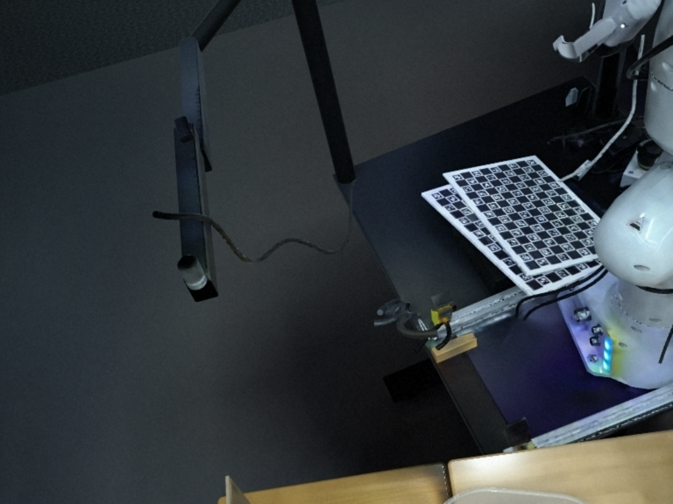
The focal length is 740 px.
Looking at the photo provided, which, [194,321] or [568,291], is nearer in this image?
[568,291]

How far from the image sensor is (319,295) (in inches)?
93.80

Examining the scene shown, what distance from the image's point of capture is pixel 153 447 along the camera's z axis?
2.139 metres

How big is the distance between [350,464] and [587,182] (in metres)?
1.023

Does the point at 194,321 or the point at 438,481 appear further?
the point at 194,321

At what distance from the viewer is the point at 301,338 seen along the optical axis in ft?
7.511

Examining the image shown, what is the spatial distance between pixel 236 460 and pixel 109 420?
0.439m

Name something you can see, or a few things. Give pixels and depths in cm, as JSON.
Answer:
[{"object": "calibration board", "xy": [563, 225], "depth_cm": 128.0}]

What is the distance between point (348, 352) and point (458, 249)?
95.1cm

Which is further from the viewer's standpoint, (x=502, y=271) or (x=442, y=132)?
(x=442, y=132)

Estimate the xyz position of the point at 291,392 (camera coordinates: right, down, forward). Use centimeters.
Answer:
(-13.2, 41.1, 217.3)

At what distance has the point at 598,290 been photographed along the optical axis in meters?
1.107

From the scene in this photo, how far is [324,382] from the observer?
2173 millimetres

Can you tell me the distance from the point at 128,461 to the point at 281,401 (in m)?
0.468

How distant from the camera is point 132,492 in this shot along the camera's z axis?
2062mm

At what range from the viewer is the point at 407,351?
219.0 cm

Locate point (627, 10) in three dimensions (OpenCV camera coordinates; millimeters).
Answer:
(392, -326, 1001)

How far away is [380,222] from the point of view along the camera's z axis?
141.7 centimetres
